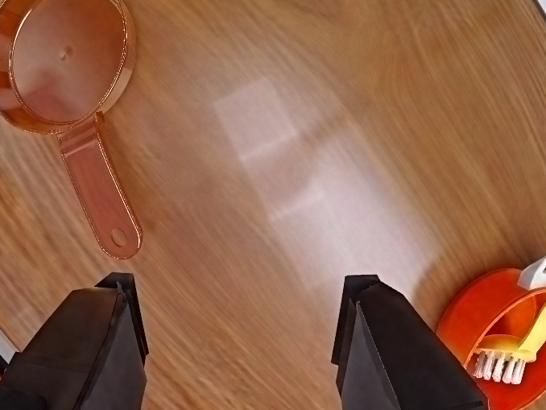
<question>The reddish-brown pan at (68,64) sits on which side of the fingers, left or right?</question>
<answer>Left.</answer>
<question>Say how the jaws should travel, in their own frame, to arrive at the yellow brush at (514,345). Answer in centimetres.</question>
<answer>14.3 cm to the right / 8.4 cm down / 6.1 cm forward.</answer>
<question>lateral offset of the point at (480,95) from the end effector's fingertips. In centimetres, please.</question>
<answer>12.3 cm to the right.</answer>
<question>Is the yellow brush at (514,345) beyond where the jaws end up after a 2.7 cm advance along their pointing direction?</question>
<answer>Yes.</answer>
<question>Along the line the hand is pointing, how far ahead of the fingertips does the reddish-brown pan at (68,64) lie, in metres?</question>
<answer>0.121 m.</answer>
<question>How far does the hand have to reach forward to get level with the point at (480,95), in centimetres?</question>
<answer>12.2 cm.</answer>
